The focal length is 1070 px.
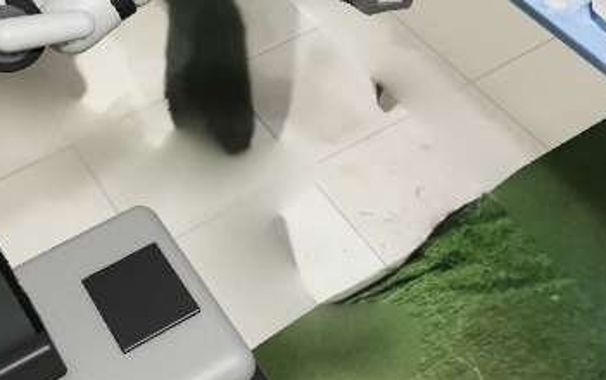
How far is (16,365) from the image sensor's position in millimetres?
1781

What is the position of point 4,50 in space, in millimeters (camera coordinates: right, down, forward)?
(-314, -147, 1158)

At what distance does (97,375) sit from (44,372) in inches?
3.40

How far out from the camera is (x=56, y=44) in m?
1.204

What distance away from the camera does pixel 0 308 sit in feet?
5.665

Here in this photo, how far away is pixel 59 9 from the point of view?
46.90 inches

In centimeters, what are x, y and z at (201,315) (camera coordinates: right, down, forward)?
(-17.6, 21.8, 189.1)

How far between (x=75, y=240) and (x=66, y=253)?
1.22 inches

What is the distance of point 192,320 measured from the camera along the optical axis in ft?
6.187

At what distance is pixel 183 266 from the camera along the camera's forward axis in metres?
1.982

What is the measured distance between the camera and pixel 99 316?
1.927 meters

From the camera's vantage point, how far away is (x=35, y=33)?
116.0 centimetres

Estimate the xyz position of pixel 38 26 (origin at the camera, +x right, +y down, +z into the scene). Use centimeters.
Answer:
(-27.9, -17.3, 116.1)

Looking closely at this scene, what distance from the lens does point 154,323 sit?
6.188 feet
